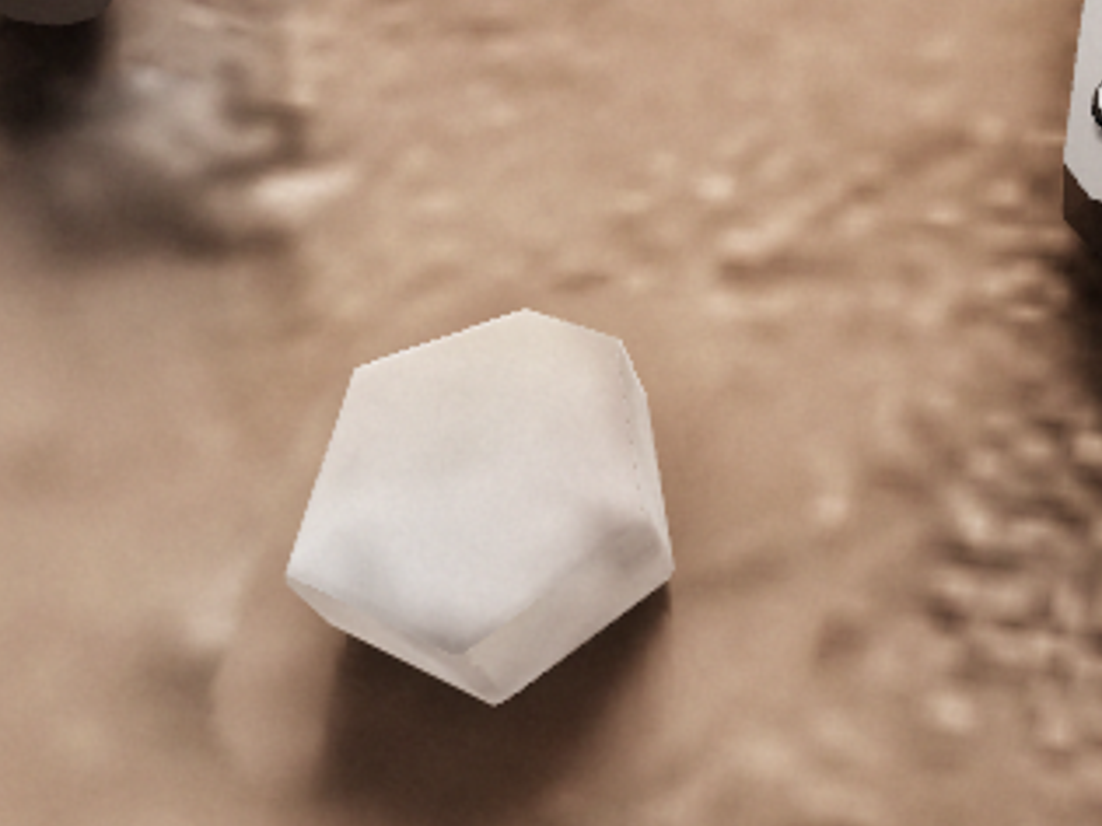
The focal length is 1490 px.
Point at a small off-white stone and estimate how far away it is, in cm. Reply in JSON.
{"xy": [516, 554], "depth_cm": 16.3}
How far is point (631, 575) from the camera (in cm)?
17.0
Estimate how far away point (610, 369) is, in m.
0.174
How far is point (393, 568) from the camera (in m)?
0.165
